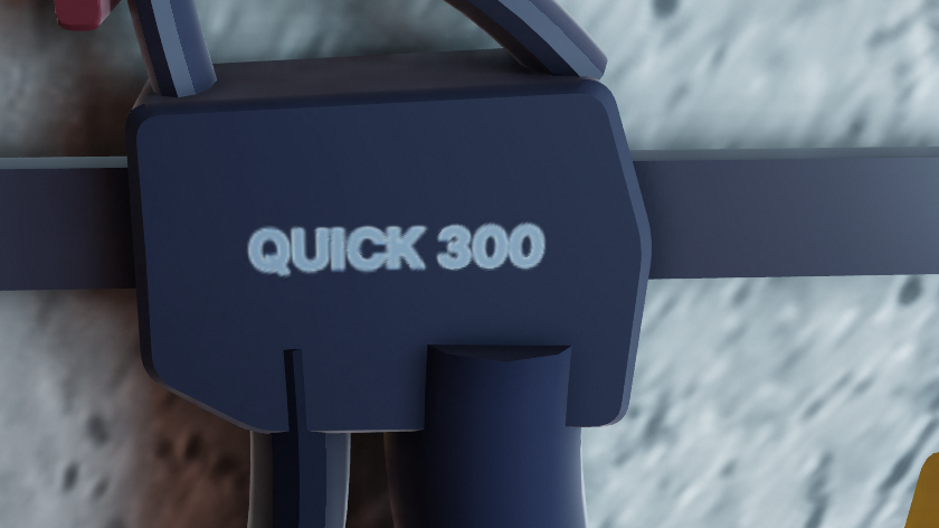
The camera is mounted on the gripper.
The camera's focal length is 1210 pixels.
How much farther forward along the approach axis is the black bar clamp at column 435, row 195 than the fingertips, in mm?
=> 75 millimeters.
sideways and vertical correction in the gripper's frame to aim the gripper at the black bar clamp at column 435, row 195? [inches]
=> The sideways and vertical offset from the gripper's axis to the black bar clamp at column 435, row 195 is 0.6 inches to the right and 0.6 inches down.
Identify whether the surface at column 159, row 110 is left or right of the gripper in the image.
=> Left, as far as I can tell.
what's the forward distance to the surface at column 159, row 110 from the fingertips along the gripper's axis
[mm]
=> I'd say 78 millimeters.
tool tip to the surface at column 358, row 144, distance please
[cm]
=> 7.7 centimeters.
